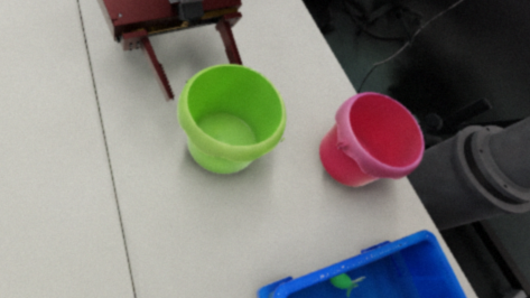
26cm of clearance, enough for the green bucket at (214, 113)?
Yep
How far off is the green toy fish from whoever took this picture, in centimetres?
The camera is 30.3cm from the green toy fish.
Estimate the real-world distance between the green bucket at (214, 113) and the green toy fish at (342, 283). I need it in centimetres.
About 26.4cm.
